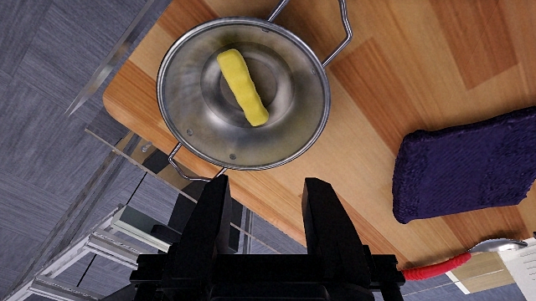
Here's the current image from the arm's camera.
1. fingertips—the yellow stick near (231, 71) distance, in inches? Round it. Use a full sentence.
The separation between the fingertips and the yellow stick near (231, 71) measures 3 in.
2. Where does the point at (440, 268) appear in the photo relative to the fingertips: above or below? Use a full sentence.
In the photo, the point at (440, 268) is below the fingertips.
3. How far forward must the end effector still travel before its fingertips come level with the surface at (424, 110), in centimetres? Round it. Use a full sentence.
The axial distance from the jaws to the surface at (424, 110) is 7 cm.
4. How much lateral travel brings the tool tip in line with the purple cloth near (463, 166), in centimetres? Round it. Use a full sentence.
Relative to the jaws, the side-to-side position of the purple cloth near (463, 166) is 15 cm to the right.
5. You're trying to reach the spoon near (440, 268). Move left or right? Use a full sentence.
Compared with the jaws, the spoon near (440, 268) is off to the right.
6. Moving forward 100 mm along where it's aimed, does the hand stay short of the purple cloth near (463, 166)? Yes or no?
No.
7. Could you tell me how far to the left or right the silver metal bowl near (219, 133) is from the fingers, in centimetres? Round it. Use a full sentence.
The left/right displacement of the silver metal bowl near (219, 133) relative to the tool tip is 4 cm to the left.
